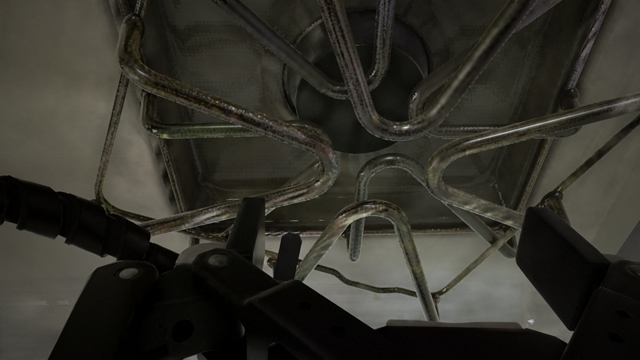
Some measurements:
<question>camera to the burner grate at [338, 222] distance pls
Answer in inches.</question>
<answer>Approx. 8.3 in.</answer>
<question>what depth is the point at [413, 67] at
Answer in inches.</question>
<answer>Approx. 8.9 in.</answer>
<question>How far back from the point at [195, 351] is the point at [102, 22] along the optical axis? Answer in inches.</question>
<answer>Approx. 4.2 in.</answer>
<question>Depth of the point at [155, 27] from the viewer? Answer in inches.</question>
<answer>Approx. 9.3 in.</answer>
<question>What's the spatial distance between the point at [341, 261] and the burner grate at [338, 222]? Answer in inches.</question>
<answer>Approx. 5.3 in.</answer>
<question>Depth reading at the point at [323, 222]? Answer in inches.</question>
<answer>Approx. 12.4 in.</answer>
